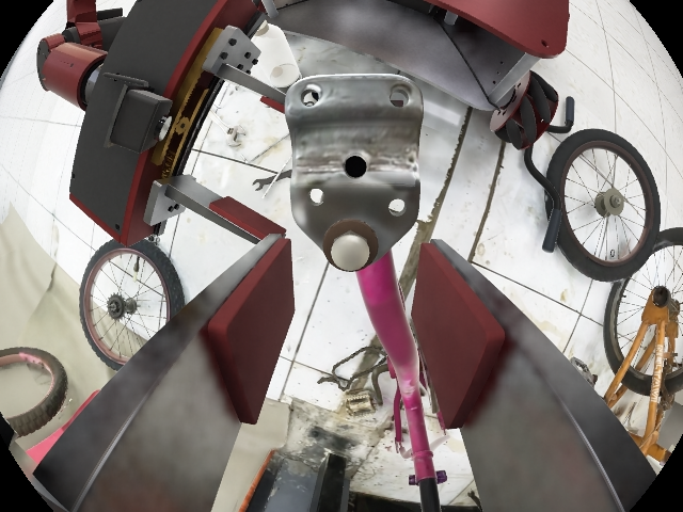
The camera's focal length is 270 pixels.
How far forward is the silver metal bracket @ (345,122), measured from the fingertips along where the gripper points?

~1.3 inches

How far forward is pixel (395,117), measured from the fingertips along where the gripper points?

~1.2 inches

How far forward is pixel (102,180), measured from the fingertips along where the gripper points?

~1.8 inches

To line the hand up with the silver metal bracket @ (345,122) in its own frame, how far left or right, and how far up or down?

0.1 inches left; 1.8 inches up

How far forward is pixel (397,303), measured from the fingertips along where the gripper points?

~5.4 inches

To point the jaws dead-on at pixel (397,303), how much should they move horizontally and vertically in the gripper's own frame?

1.6 inches right; 3.5 inches down

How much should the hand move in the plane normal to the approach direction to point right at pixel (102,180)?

5.9 inches left; 1.4 inches up

